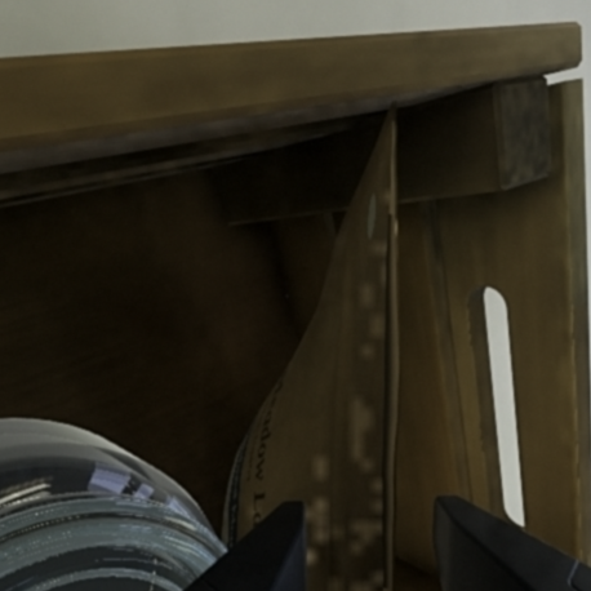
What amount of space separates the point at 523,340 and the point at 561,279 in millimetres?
23

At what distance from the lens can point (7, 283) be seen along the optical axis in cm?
19.7

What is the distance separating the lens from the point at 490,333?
35.9 centimetres

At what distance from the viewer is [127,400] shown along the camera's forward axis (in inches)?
8.56

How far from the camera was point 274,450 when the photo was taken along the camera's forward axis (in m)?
0.160

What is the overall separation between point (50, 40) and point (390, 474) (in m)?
0.187

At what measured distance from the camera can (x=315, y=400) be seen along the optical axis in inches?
5.43

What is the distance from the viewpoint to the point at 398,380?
0.320ft

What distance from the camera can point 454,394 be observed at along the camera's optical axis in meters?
0.201

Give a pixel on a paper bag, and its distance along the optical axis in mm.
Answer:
(346,417), 117 mm

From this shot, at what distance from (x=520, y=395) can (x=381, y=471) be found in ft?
0.339

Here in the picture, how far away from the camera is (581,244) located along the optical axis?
0.515ft

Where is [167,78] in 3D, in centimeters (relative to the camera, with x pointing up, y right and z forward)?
(2.7, -1.6, 9.0)

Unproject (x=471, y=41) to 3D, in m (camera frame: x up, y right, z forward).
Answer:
(0.047, 0.036, 0.127)
